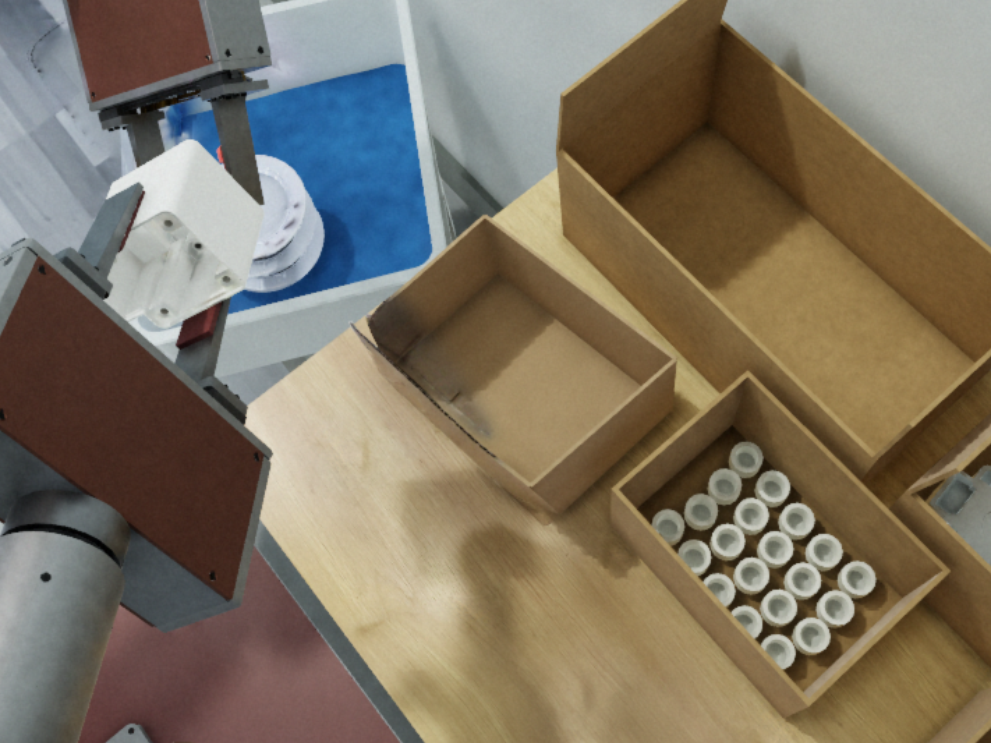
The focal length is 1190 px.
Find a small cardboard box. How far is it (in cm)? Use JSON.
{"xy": [519, 349], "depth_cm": 84.2}
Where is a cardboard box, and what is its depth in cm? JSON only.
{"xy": [721, 247], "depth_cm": 85.8}
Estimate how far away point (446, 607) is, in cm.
78.0
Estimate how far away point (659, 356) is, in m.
0.734
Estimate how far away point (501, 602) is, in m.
0.778
